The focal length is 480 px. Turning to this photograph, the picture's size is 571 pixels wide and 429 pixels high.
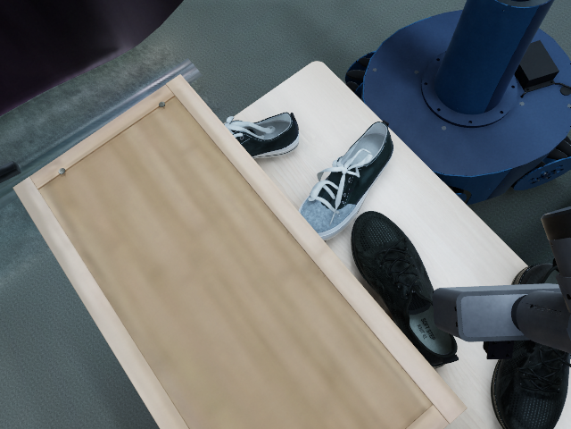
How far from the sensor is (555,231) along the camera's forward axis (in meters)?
0.314

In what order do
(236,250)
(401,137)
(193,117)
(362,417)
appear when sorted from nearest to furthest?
(362,417) < (236,250) < (193,117) < (401,137)

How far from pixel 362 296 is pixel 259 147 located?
1.611 feet

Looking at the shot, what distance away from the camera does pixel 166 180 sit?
0.522 meters

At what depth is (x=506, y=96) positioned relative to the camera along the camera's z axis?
1269 mm

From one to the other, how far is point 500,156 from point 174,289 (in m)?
1.018

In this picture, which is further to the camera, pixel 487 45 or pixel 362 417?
pixel 487 45

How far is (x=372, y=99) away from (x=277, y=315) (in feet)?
3.193

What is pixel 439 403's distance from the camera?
0.422 m

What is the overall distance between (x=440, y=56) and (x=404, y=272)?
824mm

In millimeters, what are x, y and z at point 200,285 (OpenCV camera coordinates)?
(-85, 71, 479)

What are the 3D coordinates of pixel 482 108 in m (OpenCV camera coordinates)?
(0.507, -0.273, 1.235)

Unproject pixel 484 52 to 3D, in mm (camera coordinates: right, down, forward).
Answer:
(437, -357, 1054)

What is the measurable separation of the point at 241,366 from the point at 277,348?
0.123 ft

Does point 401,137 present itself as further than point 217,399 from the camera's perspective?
Yes

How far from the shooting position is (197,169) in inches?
20.62

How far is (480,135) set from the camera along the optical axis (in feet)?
4.091

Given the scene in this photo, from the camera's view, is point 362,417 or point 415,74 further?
point 415,74

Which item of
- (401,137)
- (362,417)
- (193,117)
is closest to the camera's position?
(362,417)

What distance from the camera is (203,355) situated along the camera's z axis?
0.455 m

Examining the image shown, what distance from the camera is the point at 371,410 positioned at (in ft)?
1.399

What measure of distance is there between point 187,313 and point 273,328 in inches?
3.39

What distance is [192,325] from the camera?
1.527 ft
